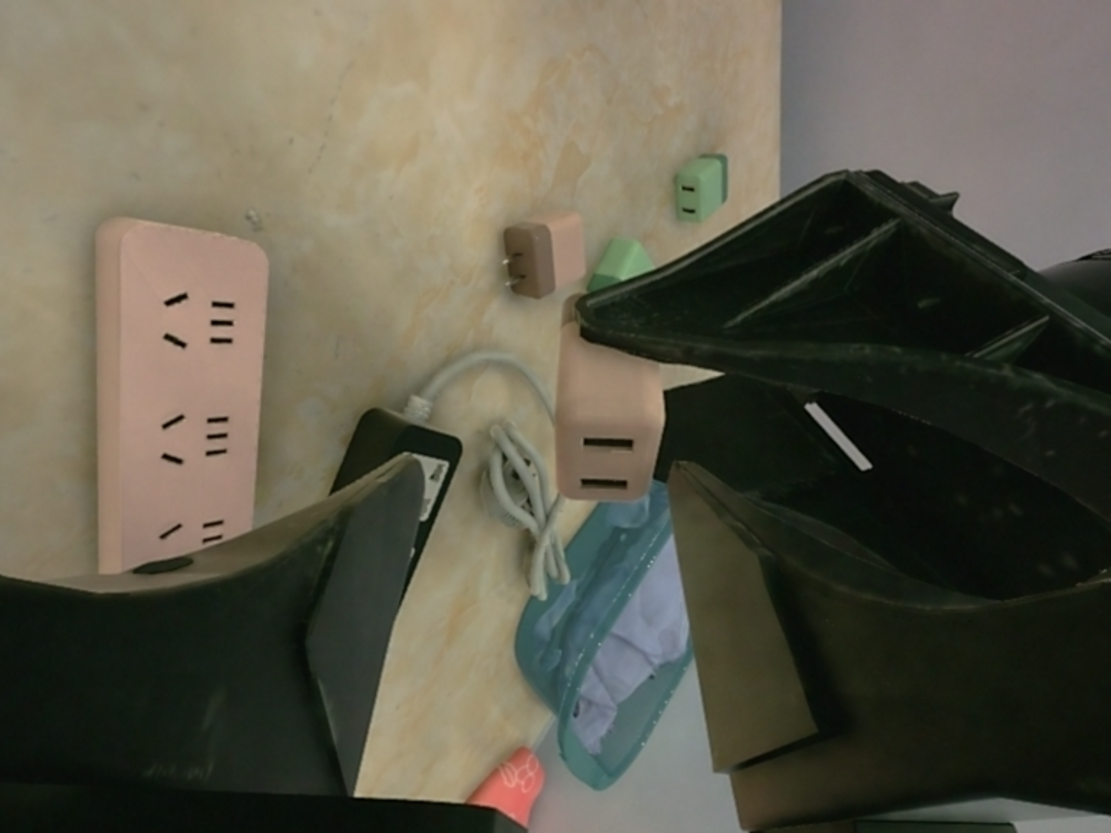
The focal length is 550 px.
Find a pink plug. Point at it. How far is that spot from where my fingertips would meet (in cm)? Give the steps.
Where the fingertips would meet: at (545, 452), depth ≈ 14.3 cm
Pink plug: at (589, 409), depth ≈ 12.8 cm
Forward = object depth - fingertip depth = 12.8 - 14.3 = -1.5 cm
Right of the fingertips ≈ 1.0 cm
Down from the fingertips ≈ -1.1 cm
Total distance = √(forward² + right² + down²) = √((-1.5)² + 1.0² + (-1.1)²) = 2.1 cm
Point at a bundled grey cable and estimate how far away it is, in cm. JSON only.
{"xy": [501, 502], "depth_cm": 34.3}
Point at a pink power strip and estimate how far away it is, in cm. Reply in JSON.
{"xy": [211, 323], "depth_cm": 19.6}
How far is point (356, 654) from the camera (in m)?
0.11
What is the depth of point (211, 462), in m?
0.20
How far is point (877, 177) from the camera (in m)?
0.14
